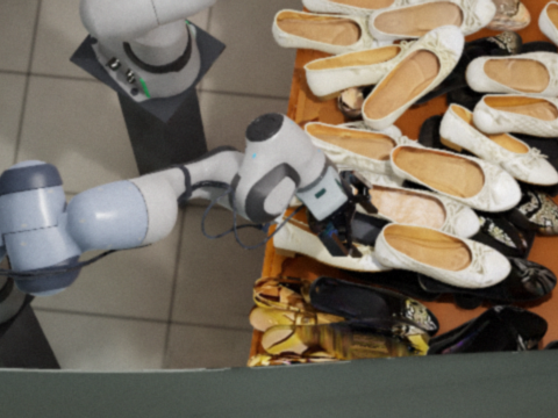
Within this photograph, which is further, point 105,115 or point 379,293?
point 105,115

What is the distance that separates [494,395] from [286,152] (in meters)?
1.287

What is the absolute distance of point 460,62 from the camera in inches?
182.92

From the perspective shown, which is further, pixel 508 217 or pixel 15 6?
pixel 15 6

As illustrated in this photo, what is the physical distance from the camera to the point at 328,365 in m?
2.729

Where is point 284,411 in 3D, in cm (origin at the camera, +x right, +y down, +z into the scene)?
(0.6, 24.0, 292.3)

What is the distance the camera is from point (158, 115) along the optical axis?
4.688 m

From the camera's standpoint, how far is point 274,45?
5555 millimetres

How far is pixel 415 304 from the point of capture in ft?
14.877

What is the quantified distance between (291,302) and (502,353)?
1.848 metres

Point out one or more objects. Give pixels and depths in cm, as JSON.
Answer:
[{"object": "white ballet flat", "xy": [415, 62], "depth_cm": 458.3}]

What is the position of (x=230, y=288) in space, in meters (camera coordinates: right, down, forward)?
(-0.105, 0.174, 5.385)

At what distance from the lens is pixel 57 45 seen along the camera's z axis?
557.1 centimetres

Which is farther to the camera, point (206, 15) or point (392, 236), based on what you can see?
point (206, 15)

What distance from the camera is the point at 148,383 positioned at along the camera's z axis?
109.30 inches

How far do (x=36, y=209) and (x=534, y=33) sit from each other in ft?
4.012

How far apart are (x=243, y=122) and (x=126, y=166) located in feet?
0.915

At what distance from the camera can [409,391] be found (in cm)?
286.1
